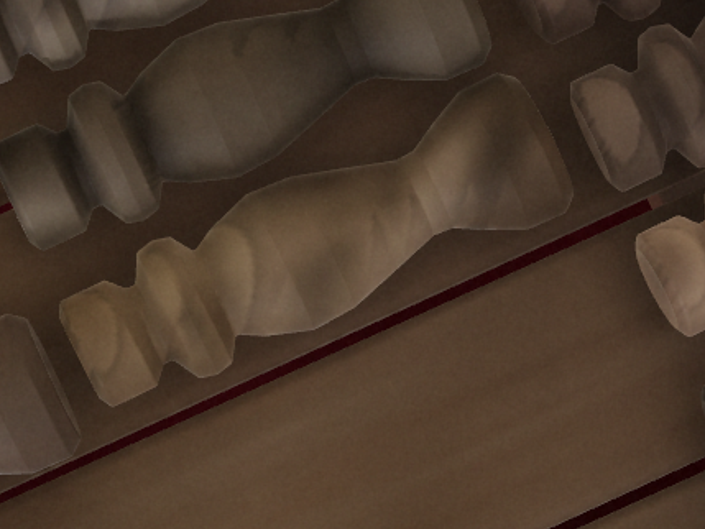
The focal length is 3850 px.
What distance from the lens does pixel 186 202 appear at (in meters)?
0.561

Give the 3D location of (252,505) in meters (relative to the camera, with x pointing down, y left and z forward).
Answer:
(0.035, 0.015, 0.557)

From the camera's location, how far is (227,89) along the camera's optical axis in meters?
0.542

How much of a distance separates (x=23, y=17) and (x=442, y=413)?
0.083 m

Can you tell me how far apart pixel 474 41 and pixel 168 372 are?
0.066 metres

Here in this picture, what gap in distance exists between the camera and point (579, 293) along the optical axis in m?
0.561

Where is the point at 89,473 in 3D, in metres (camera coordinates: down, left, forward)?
(0.030, 0.038, 0.557)

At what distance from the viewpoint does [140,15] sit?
1.805 feet

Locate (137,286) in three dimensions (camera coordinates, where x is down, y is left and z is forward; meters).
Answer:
(0.003, 0.031, 0.546)

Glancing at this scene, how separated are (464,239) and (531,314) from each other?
15mm

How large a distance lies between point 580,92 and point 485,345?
40 mm

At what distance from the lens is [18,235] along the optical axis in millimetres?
560

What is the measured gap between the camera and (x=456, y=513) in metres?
0.558

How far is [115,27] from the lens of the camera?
55.3 centimetres

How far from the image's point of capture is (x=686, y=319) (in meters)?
0.545

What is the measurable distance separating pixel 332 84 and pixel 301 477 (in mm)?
57

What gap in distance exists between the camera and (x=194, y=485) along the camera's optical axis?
557 millimetres
